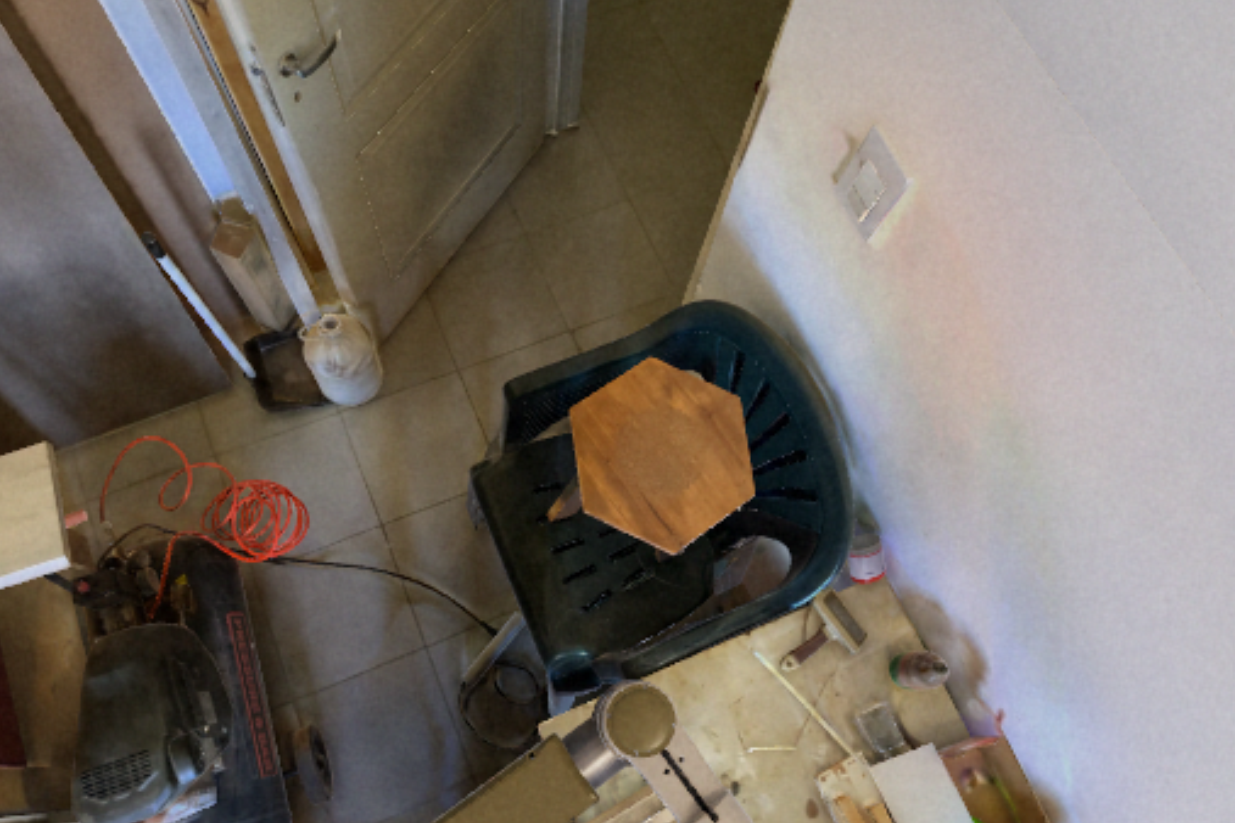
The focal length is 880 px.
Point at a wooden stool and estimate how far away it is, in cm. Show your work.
Position in the image: (627, 478)
Edges: (570, 427), (754, 496)
Size in the image = sqrt((754 - 570)^2 + (496 - 427)^2) = 197 px
Actual size ≈ 27.2 cm
Distance = focal length * actual size / size in the image = 880 * 27.2 / 197 = 121.5 cm
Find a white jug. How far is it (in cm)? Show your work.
Position in the image: (347, 376)
Edges: (312, 374), (374, 343)
Size in the image = sqrt((374 - 312)^2 + (374 - 343)^2) = 69 px
Actual size ≈ 16.6 cm
Distance = focal length * actual size / size in the image = 880 * 16.6 / 69 = 211.7 cm
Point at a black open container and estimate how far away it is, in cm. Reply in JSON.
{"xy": [283, 373], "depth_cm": 222.7}
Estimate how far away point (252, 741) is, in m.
1.67
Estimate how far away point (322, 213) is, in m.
1.66
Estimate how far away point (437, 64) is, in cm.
173.3
